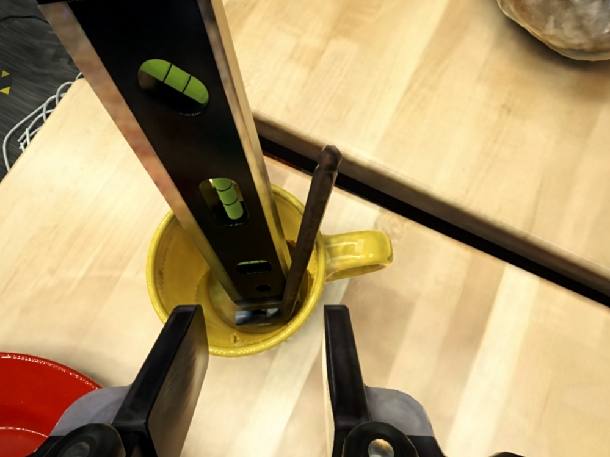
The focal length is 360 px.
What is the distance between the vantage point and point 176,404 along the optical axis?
78mm

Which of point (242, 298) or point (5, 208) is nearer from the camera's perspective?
point (242, 298)

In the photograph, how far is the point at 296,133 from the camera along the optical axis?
0.30 m

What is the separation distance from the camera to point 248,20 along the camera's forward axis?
0.33 metres

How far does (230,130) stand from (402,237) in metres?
0.19

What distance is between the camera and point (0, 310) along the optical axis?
0.26m

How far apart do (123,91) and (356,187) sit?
0.982 ft

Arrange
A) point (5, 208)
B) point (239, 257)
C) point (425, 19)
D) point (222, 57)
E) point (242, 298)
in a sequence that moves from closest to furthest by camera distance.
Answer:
point (222, 57) < point (239, 257) < point (242, 298) < point (5, 208) < point (425, 19)

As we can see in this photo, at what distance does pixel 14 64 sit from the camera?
1396 millimetres

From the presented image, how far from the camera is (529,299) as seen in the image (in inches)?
10.50

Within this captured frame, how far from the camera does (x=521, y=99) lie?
307 mm

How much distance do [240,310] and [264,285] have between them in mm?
41

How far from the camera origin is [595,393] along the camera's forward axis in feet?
0.82

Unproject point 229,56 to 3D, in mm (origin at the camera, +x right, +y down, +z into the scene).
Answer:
(-22, -51, 106)

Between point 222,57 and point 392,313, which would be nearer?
point 222,57

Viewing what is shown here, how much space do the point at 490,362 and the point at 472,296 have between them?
0.05 m

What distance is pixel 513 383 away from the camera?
252 millimetres

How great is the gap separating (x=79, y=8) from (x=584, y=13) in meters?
0.32

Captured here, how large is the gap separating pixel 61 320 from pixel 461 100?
361 millimetres

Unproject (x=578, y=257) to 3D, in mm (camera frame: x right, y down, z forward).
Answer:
(211, 23, 274)

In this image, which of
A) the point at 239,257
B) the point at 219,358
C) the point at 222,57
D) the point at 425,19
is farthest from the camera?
the point at 425,19

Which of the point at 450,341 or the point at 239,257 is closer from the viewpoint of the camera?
the point at 239,257

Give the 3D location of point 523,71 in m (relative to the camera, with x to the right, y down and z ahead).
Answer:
(0.192, -0.138, 0.314)
